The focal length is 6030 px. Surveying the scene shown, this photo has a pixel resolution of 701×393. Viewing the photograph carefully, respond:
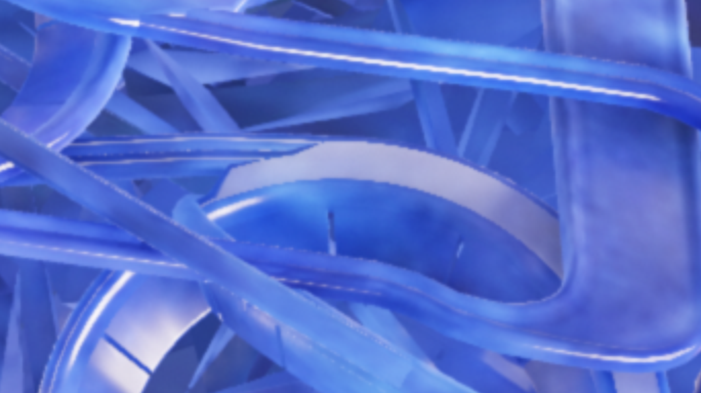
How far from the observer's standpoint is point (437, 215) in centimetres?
58.6

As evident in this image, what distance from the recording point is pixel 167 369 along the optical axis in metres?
0.74

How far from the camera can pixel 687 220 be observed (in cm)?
58.4

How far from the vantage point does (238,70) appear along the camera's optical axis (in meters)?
0.67

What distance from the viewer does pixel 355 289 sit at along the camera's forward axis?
1.858ft

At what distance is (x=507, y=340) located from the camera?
56.7cm

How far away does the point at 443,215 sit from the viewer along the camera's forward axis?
586mm

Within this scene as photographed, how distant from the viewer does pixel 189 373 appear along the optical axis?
0.74 metres

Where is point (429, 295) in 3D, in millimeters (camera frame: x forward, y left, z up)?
(568, -7, -9)

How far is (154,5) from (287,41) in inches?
0.52

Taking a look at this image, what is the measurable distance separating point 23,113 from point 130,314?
2.4cm

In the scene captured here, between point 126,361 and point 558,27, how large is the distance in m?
0.05

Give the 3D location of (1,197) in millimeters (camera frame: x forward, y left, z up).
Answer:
(723, 42, 0)

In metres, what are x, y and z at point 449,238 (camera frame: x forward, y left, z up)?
(0.586, -0.010, -0.004)

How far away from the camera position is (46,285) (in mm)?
692
